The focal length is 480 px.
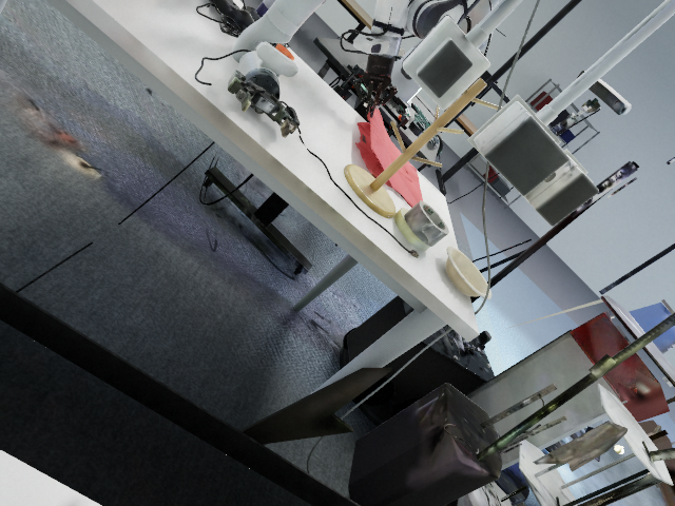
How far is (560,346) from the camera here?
1.640m

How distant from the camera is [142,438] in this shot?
116.6 centimetres

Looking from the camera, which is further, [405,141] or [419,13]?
[405,141]

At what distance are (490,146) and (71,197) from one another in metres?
1.284

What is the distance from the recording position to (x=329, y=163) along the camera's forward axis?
1086mm

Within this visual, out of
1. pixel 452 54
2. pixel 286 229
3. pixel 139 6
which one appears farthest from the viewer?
pixel 286 229

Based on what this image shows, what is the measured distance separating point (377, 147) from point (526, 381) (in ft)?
3.327

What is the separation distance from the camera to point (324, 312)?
2088 mm

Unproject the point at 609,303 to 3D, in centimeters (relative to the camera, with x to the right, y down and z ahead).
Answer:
(86.6, 16.0, 153.0)

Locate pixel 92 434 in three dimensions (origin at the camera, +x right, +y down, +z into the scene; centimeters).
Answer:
(-55.6, 41.3, 108.8)

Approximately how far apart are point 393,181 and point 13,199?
1.064m

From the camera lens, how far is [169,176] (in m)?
1.928

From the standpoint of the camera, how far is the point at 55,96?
1.752m

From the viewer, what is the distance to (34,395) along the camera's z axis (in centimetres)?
105.6

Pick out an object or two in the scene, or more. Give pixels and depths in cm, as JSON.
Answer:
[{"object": "pale yellow tape roll", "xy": [423, 247], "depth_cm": 113.6}, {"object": "wooden mug tree", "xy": [359, 179], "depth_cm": 111.7}, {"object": "cream bowl", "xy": [464, 283], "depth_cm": 112.9}]

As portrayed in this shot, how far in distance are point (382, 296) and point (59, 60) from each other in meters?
1.812

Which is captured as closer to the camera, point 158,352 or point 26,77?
point 158,352

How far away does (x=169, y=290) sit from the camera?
1.535 meters
